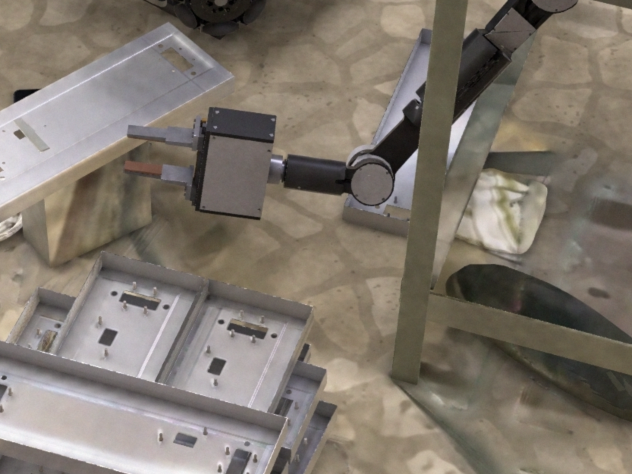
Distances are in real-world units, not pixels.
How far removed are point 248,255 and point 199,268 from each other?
6.9 cm

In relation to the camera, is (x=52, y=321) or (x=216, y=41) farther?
(x=216, y=41)

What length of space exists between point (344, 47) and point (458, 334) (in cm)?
56.0

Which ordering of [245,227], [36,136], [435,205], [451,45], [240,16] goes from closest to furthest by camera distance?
[451,45]
[435,205]
[36,136]
[245,227]
[240,16]

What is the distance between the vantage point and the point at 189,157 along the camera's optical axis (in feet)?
10.723

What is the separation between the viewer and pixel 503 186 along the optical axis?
126.19 inches

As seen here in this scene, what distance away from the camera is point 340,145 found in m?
3.295

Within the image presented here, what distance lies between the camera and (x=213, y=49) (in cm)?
342.0

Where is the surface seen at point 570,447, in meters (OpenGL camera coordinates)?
(0.312, -0.258, -2.944)

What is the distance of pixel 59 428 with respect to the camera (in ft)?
9.021

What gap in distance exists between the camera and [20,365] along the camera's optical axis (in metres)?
2.813

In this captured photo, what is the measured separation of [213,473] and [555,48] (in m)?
1.022

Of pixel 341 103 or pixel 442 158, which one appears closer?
pixel 442 158

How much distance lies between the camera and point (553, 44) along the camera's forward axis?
3453 millimetres

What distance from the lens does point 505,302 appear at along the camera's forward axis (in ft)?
9.997

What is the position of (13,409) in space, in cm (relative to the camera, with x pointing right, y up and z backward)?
(-34.9, -19.8, -276.7)

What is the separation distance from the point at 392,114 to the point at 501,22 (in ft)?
1.410
